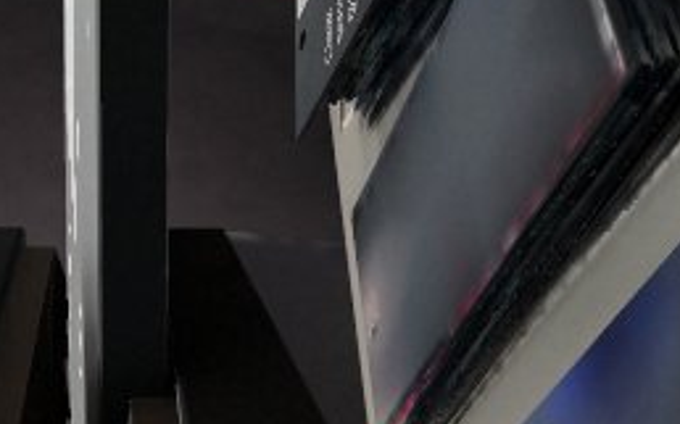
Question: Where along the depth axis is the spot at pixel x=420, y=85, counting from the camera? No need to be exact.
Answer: 43 centimeters

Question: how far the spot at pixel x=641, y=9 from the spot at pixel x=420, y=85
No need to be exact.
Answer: 14 centimeters

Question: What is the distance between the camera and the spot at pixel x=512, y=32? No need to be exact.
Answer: 36 centimeters

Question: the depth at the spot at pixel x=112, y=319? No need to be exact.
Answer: 5 centimeters

